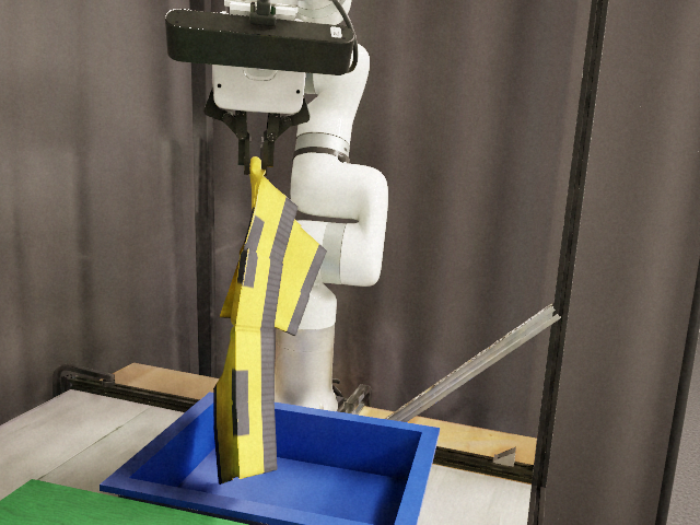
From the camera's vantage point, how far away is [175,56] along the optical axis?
0.608 m

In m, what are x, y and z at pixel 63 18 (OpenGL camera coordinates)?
(-0.476, 0.407, -1.098)

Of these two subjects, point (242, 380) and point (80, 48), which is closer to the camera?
point (242, 380)

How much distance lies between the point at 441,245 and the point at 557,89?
40.3 centimetres

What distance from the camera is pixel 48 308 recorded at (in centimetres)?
115.2

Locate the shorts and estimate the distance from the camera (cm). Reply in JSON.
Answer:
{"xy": [278, 270], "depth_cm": 76.0}

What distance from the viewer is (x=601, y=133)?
136.4 centimetres

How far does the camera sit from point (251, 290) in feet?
2.323

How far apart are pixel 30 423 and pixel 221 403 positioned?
37.8 centimetres

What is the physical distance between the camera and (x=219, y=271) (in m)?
1.529

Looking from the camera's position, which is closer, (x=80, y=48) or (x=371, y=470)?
(x=371, y=470)

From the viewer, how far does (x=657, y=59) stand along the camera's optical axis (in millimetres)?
1314

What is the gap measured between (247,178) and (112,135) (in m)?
0.337

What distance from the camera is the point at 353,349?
5.005 feet

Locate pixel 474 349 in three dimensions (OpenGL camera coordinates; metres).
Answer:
(0.281, -0.197, -1.486)

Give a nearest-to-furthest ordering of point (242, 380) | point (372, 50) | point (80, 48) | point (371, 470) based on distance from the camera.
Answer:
point (242, 380)
point (371, 470)
point (80, 48)
point (372, 50)

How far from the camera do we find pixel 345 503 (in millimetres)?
842

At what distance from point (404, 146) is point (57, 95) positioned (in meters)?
0.684
